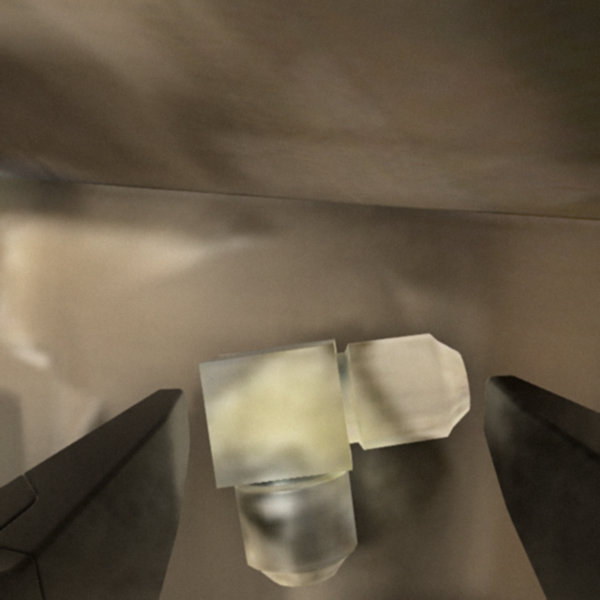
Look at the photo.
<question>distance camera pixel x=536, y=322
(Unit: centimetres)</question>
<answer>~11.8 centimetres</answer>
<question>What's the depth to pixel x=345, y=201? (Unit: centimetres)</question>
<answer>~11.7 centimetres</answer>
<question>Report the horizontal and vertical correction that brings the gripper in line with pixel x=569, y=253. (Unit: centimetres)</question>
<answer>4.1 centimetres to the right, 2.3 centimetres up</answer>
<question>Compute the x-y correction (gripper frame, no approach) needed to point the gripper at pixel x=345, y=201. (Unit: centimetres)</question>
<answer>0.2 centimetres to the right, 3.2 centimetres up</answer>
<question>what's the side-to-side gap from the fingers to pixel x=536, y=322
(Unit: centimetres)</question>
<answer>3.5 centimetres to the right</answer>
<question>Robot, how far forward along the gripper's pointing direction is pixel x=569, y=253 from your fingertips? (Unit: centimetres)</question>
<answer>~1.4 centimetres</answer>
